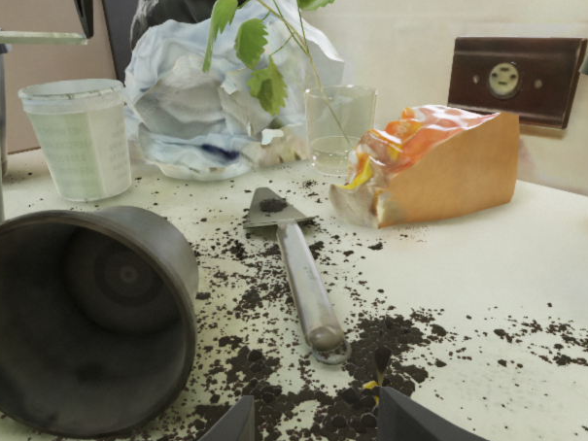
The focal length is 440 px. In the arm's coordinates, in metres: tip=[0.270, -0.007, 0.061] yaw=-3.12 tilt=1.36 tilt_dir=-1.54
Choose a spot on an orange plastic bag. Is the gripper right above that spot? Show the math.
Orange plastic bag: at (459, 158)
Where the gripper would land: below the picture
Offset right in the picture ≈ 0.127 m
Offset up in the picture ≈ 0.244 m
Picture right, in the arm's axes = (cos(yaw), sin(yaw)) = (cos(-3.12), sin(-3.12)) = (-1.000, -0.022)
Picture up, in the arm's axes = (-sin(yaw), cos(yaw)) = (0.022, -1.000)
Move = offset right × picture right + offset up × picture up = 0.127 × (-1.000, -0.022) + 0.244 × (0.022, -1.000) = (-0.122, -0.247) m
Goal = tip + move = (0.270, -0.007) + (-0.122, -0.247) = (0.148, -0.254) m
Length of the move = √((-0.122)² + (-0.247)²) = 0.275 m
Lined up (within 0.02 m)? 0.275 ≥ 0.02, so no
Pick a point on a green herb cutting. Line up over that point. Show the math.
Green herb cutting: at (266, 78)
Where the gripper would land: below the picture
Offset right in the picture ≈ -0.022 m
Offset up in the picture ≈ 0.371 m
Picture right, in the arm's axes = (cos(yaw), sin(yaw)) = (cos(-3.12), sin(-3.12)) = (-1.000, -0.022)
Picture up, in the arm's axes = (-sin(yaw), cos(yaw)) = (0.022, -1.000)
Move = offset right × picture right + offset up × picture up = -0.022 × (-1.000, -0.022) + 0.371 × (0.022, -1.000) = (0.030, -0.371) m
Goal = tip + move = (0.270, -0.007) + (0.030, -0.371) = (0.300, -0.378) m
Length of the move = √(0.030² + (-0.371)²) = 0.372 m
Lined up to begin with (within 0.02 m)? 0.372 ≥ 0.02, so no
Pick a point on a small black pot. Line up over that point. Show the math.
Small black pot: at (67, 318)
Where the gripper would land: below the picture
Offset right in the picture ≈ -0.129 m
Offset up in the picture ≈ 0.113 m
Picture right, in the arm's axes = (cos(yaw), sin(yaw)) = (cos(-3.12), sin(-3.12)) = (-1.000, -0.022)
Picture up, in the arm's axes = (-sin(yaw), cos(yaw)) = (0.022, -1.000)
Move = offset right × picture right + offset up × picture up = -0.129 × (-1.000, -0.022) + 0.113 × (0.022, -1.000) = (0.131, -0.110) m
Goal = tip + move = (0.270, -0.007) + (0.131, -0.110) = (0.401, -0.117) m
Length of the move = √(0.131² + (-0.110)²) = 0.171 m
Lined up to begin with (within 0.02 m)? 0.171 ≥ 0.02, so no
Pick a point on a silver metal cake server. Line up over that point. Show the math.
Silver metal cake server: at (313, 291)
Where the gripper would land: below the picture
Offset right in the picture ≈ 0.008 m
Offset up in the picture ≈ 0.135 m
Picture right, in the arm's axes = (cos(yaw), sin(yaw)) = (cos(-3.12), sin(-3.12)) = (-1.000, -0.022)
Picture up, in the arm's axes = (-sin(yaw), cos(yaw)) = (0.022, -1.000)
Move = offset right × picture right + offset up × picture up = 0.008 × (-1.000, -0.022) + 0.135 × (0.022, -1.000) = (-0.005, -0.135) m
Goal = tip + move = (0.270, -0.007) + (-0.005, -0.135) = (0.265, -0.142) m
Length of the move = √((-0.005)² + (-0.135)²) = 0.135 m
Lined up to begin with (within 0.02 m)? 0.135 ≥ 0.02, so no
